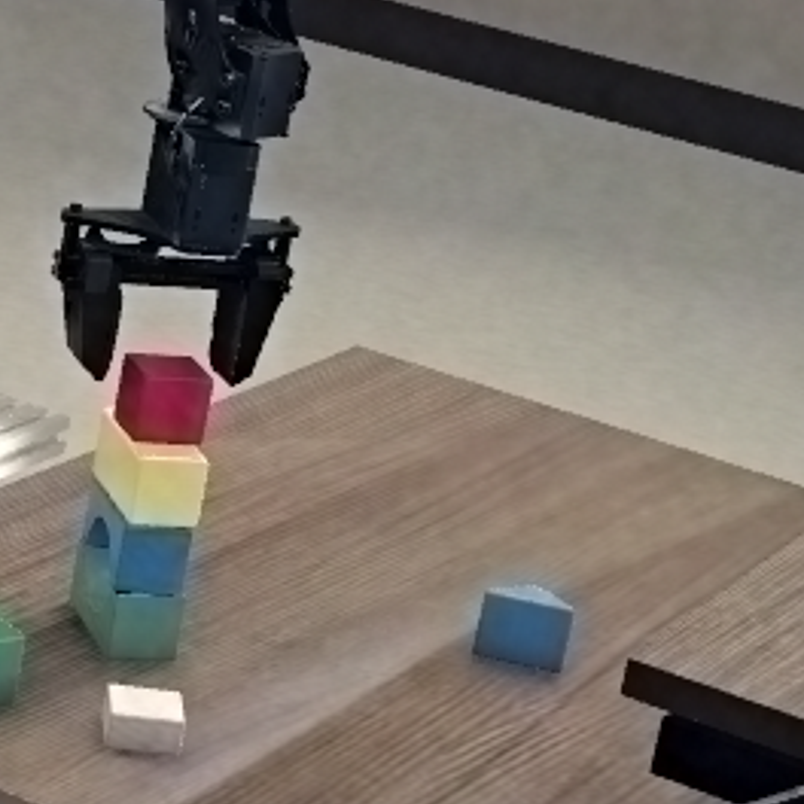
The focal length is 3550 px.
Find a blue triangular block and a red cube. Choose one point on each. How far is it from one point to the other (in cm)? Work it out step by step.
Blue triangular block: at (525, 616), depth ≈ 150.9 cm
Red cube: at (162, 394), depth ≈ 143.2 cm
Gap in the image plane ≈ 18.2 cm
Depth gap = 150.9 - 143.2 = 7.7 cm
Straight-line distance = √(gap in the image plane² + depth gap²) = √(18.2² + 7.7²) = 19.8 cm
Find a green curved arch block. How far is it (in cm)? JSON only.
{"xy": [92, 592], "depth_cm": 148.9}
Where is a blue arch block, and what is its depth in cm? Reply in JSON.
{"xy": [162, 574], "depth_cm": 144.7}
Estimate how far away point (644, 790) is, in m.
1.41
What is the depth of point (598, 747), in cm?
144.5
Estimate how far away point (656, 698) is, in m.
1.17
